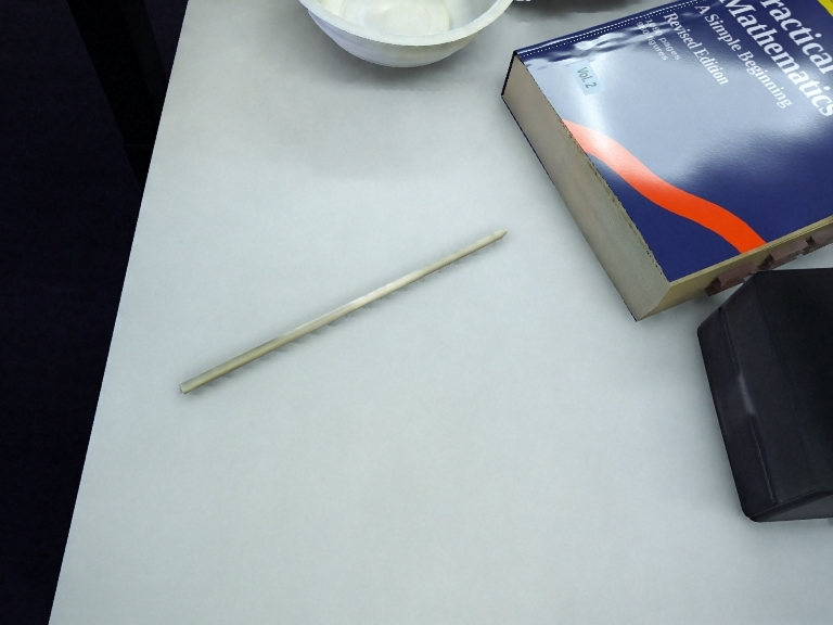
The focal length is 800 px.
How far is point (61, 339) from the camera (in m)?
1.237
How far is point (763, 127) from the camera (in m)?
0.485
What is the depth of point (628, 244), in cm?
45.6
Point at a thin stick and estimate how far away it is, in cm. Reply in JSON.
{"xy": [376, 294], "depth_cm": 46.1}
